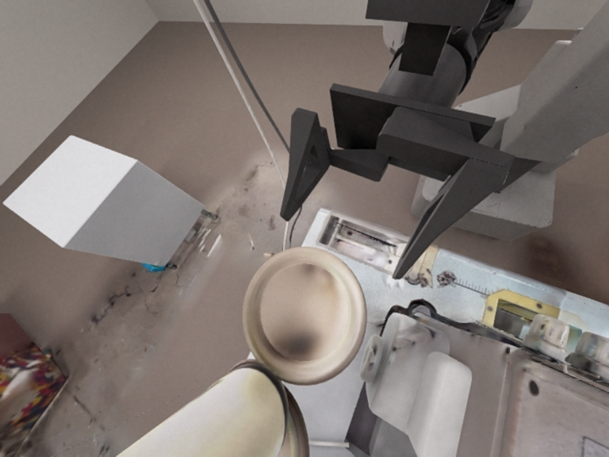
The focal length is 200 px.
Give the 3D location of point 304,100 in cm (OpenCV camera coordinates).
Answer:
(0.3, -109.9, 170.2)

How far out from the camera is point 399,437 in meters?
0.306

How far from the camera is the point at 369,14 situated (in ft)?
0.274

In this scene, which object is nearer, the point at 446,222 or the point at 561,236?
the point at 446,222

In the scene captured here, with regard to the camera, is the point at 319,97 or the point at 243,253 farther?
the point at 319,97

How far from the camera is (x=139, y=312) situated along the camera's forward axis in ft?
4.305

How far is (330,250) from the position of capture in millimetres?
432

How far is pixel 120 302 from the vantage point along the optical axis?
136.5cm

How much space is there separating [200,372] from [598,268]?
2.065m

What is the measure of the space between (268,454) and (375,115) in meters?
0.242

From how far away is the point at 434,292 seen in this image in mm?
368

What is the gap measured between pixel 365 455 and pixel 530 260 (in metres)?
1.245

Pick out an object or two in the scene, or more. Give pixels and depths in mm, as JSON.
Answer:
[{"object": "built-in tool tray", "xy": [380, 252], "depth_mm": 424}, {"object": "thread cone holder", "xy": [295, 316], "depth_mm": 207}, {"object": "white cord", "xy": [227, 64], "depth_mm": 285}]

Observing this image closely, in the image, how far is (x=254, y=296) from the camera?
0.216m

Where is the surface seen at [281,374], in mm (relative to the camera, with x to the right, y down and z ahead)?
(-22, 136, 184)

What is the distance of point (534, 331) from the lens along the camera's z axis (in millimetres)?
180

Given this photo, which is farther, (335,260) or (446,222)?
(335,260)

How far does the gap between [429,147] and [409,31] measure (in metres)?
0.059
